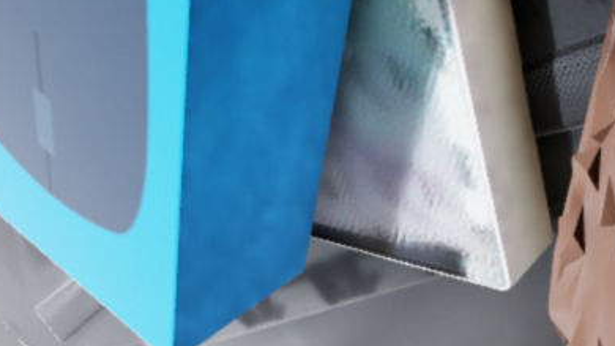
To grasp pixel <454, 8>, the jaws have to slide right.
From the lens, pixel <454, 8> is about 19.7 cm away.
